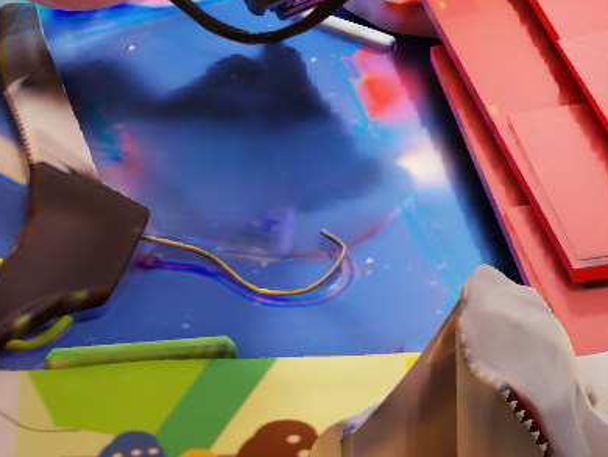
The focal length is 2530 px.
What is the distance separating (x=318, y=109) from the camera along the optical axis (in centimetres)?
124.6

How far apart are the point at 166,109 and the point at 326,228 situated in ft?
0.400

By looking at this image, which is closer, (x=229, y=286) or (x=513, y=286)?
(x=513, y=286)

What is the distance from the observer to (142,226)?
1.164 meters

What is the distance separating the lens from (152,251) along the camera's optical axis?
1166 millimetres

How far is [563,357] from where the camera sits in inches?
36.38

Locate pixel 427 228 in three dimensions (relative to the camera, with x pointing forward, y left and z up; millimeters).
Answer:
(1173, -57, 0)

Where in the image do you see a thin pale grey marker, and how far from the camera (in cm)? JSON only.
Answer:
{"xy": [390, 46], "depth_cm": 127.8}

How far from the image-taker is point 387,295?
1.137 metres

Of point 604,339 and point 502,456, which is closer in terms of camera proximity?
point 502,456

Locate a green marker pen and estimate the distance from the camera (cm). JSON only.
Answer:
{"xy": [212, 350], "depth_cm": 109.9}

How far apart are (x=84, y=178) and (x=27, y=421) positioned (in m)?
0.162

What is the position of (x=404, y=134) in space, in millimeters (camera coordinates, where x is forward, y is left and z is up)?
(1228, -49, 45)

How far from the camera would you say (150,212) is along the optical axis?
117.1 centimetres

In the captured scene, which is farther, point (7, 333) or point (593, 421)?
point (7, 333)

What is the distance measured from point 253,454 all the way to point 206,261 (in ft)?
0.473

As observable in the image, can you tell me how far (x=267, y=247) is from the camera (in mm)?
1167

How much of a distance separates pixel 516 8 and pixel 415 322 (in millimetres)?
194

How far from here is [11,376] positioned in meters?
1.096
